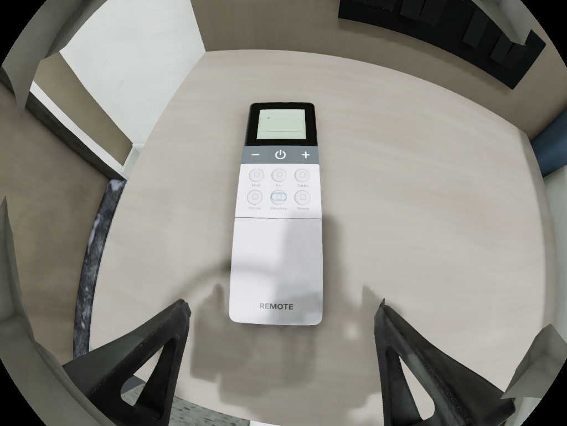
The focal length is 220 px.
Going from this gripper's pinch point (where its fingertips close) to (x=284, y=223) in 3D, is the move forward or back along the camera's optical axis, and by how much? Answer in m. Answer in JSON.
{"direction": "forward", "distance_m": 0.039}

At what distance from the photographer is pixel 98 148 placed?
1.358ft

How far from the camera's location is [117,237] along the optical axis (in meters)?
0.15

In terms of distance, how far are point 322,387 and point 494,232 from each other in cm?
20.8

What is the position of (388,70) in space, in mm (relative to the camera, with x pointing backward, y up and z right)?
(-214, 179, 133)

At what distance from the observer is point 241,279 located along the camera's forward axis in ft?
0.40

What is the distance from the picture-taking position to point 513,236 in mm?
140

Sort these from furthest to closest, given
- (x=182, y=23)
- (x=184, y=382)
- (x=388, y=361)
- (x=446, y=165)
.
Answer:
(x=182, y=23)
(x=446, y=165)
(x=184, y=382)
(x=388, y=361)

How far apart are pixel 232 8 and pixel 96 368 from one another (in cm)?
31.5

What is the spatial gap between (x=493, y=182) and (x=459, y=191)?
68 millimetres

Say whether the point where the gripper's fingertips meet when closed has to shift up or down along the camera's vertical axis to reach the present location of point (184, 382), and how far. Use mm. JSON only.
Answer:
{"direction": "down", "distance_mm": 74}

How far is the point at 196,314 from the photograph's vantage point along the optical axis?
0.434 ft

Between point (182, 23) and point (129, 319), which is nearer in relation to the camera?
point (129, 319)

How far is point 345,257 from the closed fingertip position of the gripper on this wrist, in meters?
0.07

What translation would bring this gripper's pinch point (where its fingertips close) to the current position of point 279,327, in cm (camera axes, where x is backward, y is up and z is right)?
(-3.5, -2.6, -0.2)

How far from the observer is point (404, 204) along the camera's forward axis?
0.509ft

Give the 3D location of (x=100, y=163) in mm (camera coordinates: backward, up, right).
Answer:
(-446, 137, -504)

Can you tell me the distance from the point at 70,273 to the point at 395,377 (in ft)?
2.49

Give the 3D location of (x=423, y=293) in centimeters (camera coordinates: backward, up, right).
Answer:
(-13.2, -5.9, 10.3)

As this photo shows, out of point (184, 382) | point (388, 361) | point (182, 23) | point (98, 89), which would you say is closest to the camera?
point (388, 361)

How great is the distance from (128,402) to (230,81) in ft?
2.54

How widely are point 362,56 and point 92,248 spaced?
783 millimetres

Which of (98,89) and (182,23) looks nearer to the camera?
(182,23)

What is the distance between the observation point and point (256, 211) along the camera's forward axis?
13.6 centimetres

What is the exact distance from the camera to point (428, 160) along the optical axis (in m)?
0.17

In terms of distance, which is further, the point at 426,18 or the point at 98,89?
the point at 98,89

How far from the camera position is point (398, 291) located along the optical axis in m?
0.13
